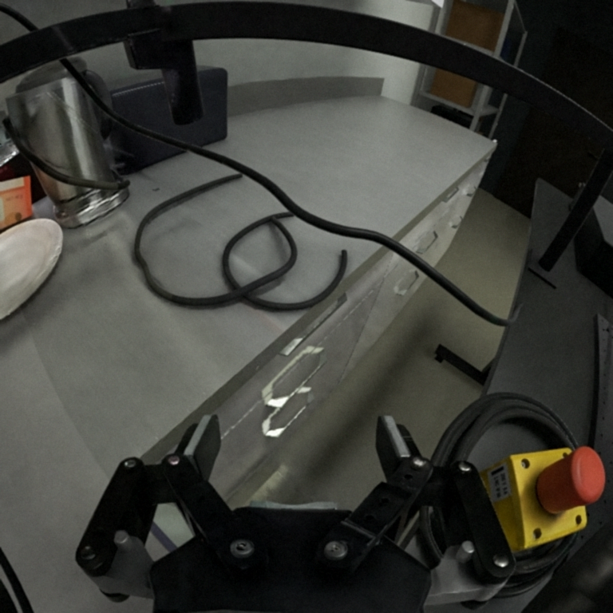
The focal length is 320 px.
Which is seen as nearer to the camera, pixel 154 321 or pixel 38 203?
pixel 154 321

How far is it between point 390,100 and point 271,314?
148.5 centimetres

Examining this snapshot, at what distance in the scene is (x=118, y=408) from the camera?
25.6 centimetres

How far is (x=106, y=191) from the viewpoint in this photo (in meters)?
0.44

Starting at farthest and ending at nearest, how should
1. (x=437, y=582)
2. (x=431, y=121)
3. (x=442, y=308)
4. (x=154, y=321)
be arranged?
(x=442, y=308)
(x=431, y=121)
(x=154, y=321)
(x=437, y=582)

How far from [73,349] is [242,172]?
0.926 ft

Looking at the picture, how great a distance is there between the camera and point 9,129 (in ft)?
0.92

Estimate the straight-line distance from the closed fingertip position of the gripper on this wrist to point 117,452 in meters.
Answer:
0.19

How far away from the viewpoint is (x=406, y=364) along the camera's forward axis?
1.41 metres

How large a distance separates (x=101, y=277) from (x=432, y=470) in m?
0.42

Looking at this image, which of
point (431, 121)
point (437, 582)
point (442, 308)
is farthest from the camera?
point (442, 308)

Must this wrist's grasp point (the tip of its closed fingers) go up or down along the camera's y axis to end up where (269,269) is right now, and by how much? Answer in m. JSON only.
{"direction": "up", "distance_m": 0.109}

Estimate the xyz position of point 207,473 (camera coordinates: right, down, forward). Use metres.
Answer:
(-0.046, 0.077, 0.128)

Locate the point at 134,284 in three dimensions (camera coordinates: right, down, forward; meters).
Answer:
(-0.215, -0.027, 0.358)

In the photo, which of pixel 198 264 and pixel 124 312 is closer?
pixel 124 312

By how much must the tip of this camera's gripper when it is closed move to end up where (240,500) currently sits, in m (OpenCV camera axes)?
(-0.226, 0.617, 0.787)

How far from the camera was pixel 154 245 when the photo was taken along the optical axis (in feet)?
1.34

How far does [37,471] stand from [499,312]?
2.11 metres

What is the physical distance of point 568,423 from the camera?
0.825 ft

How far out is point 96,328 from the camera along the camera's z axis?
1.012ft

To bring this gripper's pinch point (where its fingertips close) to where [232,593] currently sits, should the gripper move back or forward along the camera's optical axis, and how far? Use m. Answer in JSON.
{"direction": "back", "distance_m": 0.111}

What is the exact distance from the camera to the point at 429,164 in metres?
0.74

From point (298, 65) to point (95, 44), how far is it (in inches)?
40.93

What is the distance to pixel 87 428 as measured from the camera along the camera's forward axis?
0.774 feet

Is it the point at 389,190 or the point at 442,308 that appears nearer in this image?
the point at 389,190

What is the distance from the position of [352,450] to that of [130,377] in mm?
1037

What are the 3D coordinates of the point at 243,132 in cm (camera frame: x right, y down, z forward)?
(-16.4, -45.0, 72.8)
